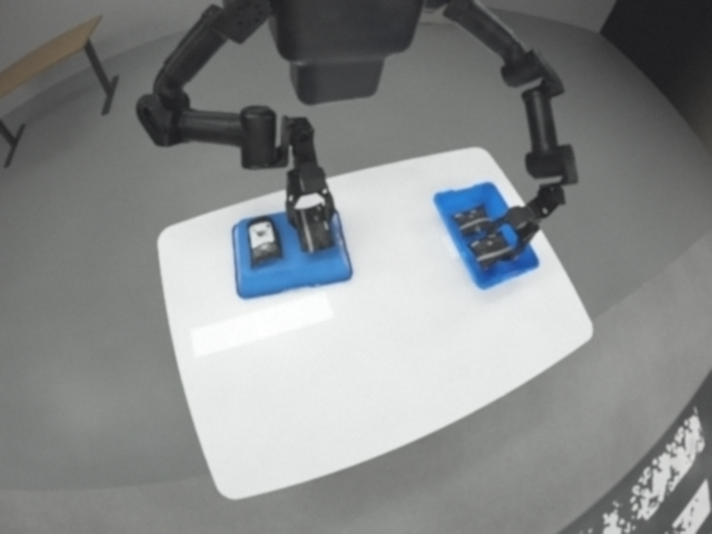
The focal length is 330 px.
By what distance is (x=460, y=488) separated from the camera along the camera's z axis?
1291mm

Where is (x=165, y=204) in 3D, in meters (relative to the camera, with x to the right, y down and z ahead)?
(-1.171, -0.386, 1.798)

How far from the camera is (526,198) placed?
2028 millimetres

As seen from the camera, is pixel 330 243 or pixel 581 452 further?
pixel 581 452

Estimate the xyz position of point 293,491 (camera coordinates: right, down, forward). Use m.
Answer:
(-0.282, 1.005, 1.248)

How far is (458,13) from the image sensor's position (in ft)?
1.964

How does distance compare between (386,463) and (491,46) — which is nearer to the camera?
(491,46)

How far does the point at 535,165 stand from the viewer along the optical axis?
71.3 centimetres

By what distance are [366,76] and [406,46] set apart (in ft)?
0.424

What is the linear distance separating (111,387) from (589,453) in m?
2.625

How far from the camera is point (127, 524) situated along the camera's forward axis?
104.2 cm

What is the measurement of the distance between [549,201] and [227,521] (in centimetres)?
175.1

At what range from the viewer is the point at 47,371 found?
1.296 m

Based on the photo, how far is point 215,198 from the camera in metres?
1.835

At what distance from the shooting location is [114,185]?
72.27 inches

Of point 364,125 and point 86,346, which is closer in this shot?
point 86,346

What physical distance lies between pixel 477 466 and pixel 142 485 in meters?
1.646
